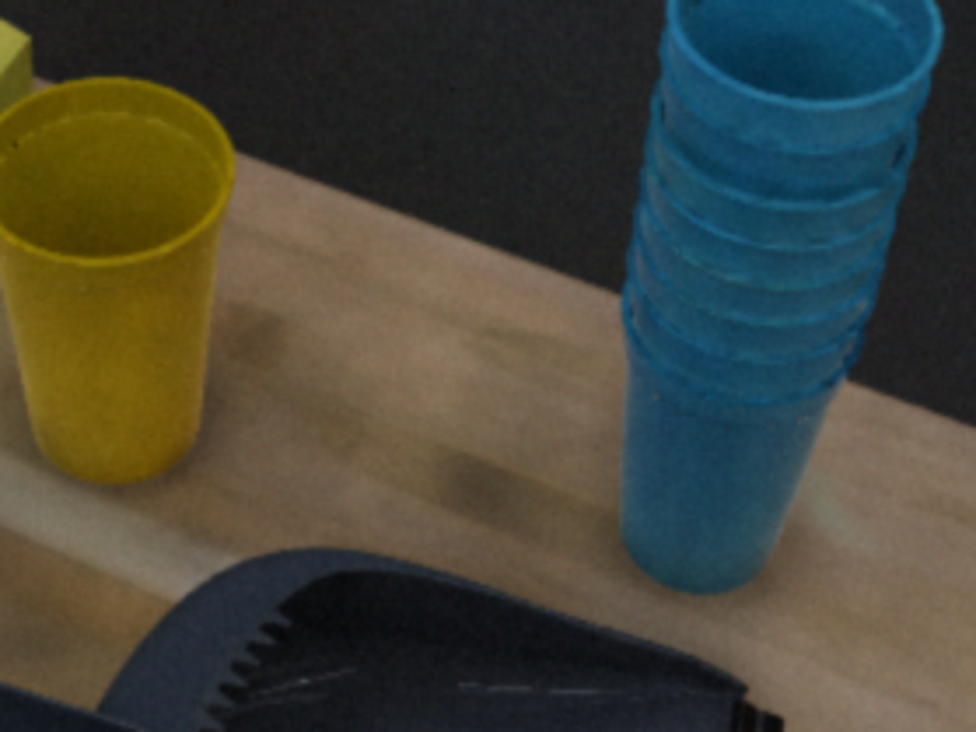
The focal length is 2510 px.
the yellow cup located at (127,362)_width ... 7cm.
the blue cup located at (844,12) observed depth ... 73cm.
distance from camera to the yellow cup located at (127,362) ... 83cm.
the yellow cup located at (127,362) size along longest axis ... 14cm.
